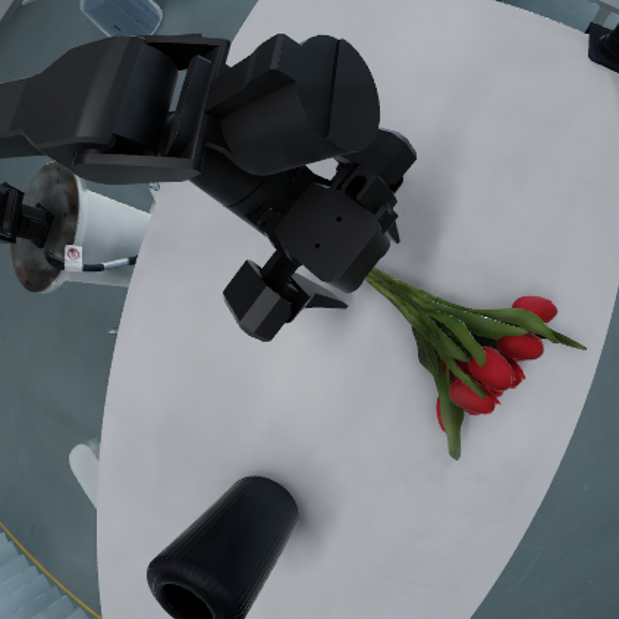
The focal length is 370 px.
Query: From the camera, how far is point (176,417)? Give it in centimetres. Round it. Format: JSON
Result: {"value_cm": 46}
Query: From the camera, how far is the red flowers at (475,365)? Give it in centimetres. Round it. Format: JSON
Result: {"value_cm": 30}
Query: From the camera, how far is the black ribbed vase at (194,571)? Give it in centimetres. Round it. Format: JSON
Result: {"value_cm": 24}
